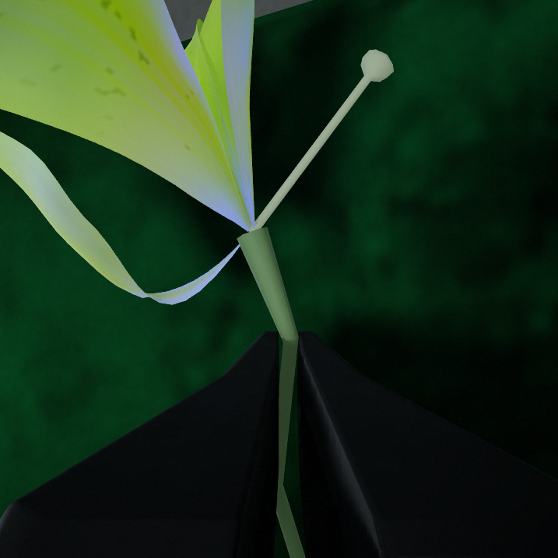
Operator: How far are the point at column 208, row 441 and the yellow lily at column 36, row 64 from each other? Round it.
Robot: ~2 in.
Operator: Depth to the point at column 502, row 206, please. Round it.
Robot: ~6 in.
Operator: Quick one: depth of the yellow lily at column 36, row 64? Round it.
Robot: ~3 in.
